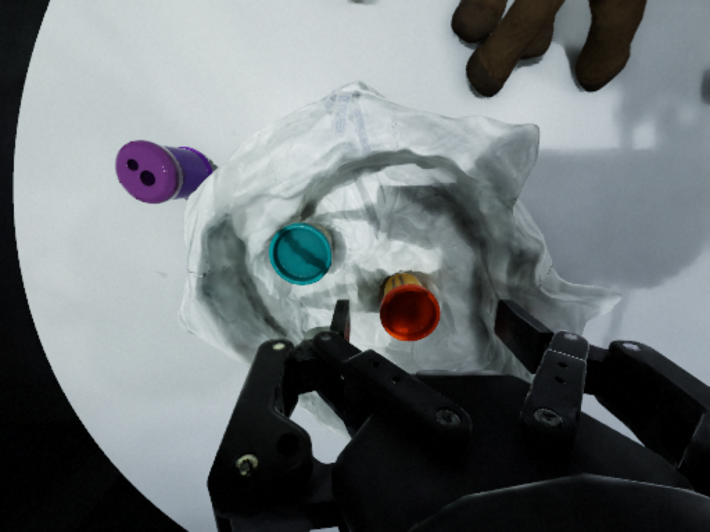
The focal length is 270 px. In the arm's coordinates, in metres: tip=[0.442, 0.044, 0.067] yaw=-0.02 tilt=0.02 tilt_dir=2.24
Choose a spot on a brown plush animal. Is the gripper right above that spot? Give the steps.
Brown plush animal: pixel (477, 17)
Going straight down, the gripper lands at: (399, 261)
Error right in the picture ≈ 0.047 m
Error up in the picture ≈ 0.185 m
Picture right, in the arm's axes = (cos(yaw), sin(yaw)) = (cos(-0.02), sin(-0.02)) = (1.000, -0.020)
Picture up, in the arm's axes = (-sin(yaw), cos(yaw)) = (0.020, 1.000)
Move = error right · picture right + error up · picture up = 0.047 · (1.000, -0.020) + 0.185 · (0.020, 1.000) = (0.051, 0.184) m
Goal = tip + move = (0.442, 0.044) + (0.051, 0.184) = (0.493, 0.228) m
Length of the move = √(0.051² + 0.184²) = 0.191 m
Lined up (within 0.02 m)? 0.191 ≥ 0.02, so no
